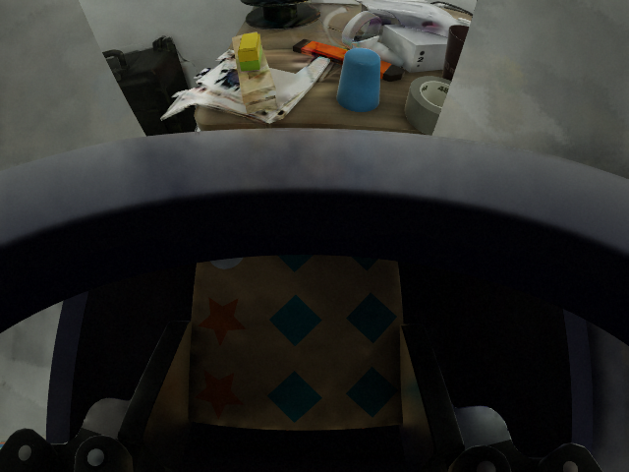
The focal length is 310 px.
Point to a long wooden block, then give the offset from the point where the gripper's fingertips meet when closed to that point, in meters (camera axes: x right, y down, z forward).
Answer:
(256, 83), offset (-0.087, -0.270, 0.353)

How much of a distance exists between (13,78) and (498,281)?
0.234m

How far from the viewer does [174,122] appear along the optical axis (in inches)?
39.15

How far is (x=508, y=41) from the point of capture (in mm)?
119

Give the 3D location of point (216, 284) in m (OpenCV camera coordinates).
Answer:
(-0.026, 0.013, 0.080)

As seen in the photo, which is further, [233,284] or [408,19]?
[408,19]

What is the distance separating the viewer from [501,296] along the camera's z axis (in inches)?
4.56

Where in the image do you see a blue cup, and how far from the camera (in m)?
(353,92), 0.447 m

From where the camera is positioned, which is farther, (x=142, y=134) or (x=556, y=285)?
(x=142, y=134)

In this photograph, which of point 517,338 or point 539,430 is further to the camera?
point 517,338

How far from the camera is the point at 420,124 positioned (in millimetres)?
446

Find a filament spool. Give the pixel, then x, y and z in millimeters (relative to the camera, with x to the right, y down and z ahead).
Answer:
(267, 22), at (-118, -541, 645)

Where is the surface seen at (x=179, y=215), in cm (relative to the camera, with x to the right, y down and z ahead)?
(-1.1, -0.2, 2.4)

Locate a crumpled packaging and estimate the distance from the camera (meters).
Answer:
(207, 92), 0.501 meters

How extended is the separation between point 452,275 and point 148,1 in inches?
47.39

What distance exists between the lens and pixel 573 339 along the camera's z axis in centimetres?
7.1

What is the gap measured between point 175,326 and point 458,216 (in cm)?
7.2

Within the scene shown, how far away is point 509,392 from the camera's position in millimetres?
97

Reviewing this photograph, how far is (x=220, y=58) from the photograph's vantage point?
56.2cm

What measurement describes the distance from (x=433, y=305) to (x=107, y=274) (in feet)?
0.608

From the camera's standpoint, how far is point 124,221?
0.075 ft
